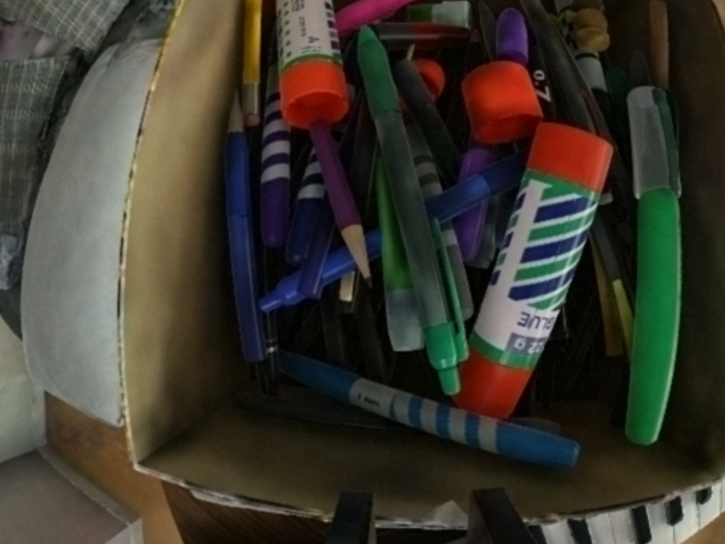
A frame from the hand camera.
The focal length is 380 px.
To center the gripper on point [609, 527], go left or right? right
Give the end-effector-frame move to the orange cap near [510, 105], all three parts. right 31 mm, up 113 mm, forward 32 mm
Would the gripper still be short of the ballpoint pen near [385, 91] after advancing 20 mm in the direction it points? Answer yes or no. yes
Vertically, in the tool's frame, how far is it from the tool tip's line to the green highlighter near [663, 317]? up 44 mm
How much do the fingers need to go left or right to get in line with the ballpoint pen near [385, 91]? left 10 mm
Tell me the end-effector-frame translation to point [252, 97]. left 64 mm, up 131 mm, forward 54 mm
